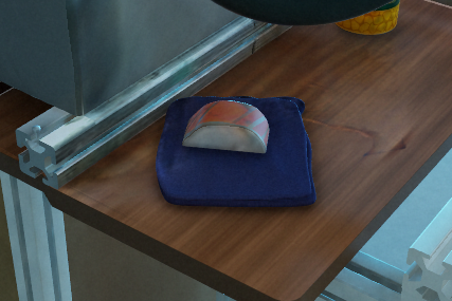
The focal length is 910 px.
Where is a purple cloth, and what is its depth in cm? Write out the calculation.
Position in the image: (289, 169)
Endpoints: (156, 151), (312, 151)
Span in pixels = 312 - 156 = 156 px
Physical span ≈ 12.0 cm
Distance = focal length × physical span / span in pixels = 910 × 12.0 / 156 = 70.0 cm
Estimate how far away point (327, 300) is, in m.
0.647
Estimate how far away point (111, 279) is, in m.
1.172
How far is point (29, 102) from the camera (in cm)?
76.0
